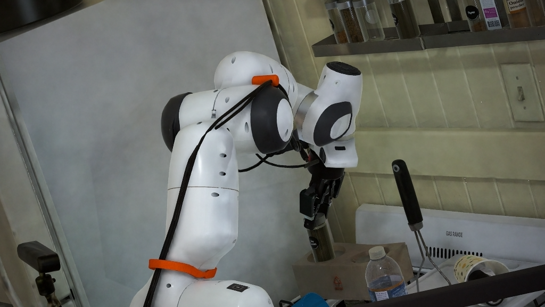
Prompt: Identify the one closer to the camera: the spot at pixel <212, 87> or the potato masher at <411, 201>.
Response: potato masher at <411, 201>

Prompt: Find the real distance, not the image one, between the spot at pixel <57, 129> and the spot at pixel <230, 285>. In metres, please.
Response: 0.70

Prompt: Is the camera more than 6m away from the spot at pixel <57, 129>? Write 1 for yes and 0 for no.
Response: 0

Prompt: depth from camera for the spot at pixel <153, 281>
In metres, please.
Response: 2.11

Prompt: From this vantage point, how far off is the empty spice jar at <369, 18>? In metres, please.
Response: 2.75

